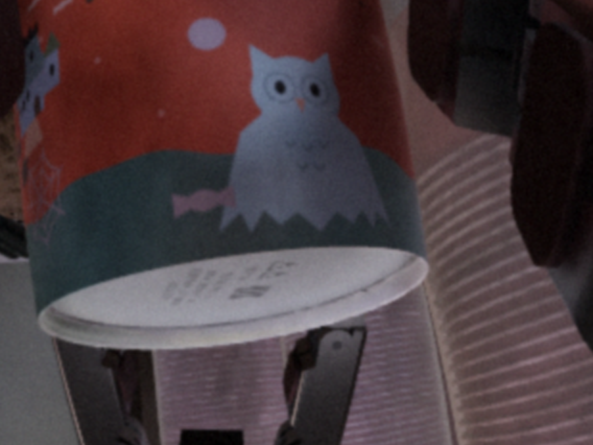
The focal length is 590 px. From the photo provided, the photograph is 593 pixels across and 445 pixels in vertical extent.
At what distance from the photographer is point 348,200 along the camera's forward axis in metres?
0.15

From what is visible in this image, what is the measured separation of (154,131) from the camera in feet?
0.47

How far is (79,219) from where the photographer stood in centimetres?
14.6

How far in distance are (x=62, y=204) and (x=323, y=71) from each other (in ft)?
0.26

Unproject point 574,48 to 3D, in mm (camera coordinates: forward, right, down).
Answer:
(61, 33, -19)

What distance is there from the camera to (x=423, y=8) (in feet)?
0.41

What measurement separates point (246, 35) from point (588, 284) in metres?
0.12

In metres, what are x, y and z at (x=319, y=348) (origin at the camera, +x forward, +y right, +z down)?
(0.293, 0.012, 0.063)

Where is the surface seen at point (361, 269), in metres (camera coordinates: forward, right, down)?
(0.211, 0.023, 0.017)

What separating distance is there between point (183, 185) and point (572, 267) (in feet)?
0.31

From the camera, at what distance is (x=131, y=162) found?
14.2 cm

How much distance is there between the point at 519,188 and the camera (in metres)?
0.08

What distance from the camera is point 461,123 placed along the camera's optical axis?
119mm

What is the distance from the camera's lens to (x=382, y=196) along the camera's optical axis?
15.9 centimetres

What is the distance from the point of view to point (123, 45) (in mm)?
150
